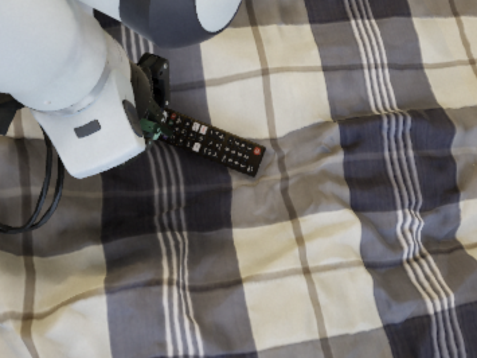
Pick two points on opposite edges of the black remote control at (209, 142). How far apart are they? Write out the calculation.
Physical span: about 4.2 cm
Endpoints: (204, 157), (216, 126)
Apparent span = sqrt((216 - 204)^2 + (157 - 126)^2) = 33 px
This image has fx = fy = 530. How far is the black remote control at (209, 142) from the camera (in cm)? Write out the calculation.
Depth = focal length * physical span / apparent span = 530 * 4.2 / 33 = 67.5 cm
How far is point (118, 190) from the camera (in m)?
0.648
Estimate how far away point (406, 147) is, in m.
0.710
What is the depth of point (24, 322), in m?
0.526
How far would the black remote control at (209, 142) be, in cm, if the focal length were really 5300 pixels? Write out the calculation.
Depth = focal length * physical span / apparent span = 5300 * 4.2 / 33 = 674.5 cm
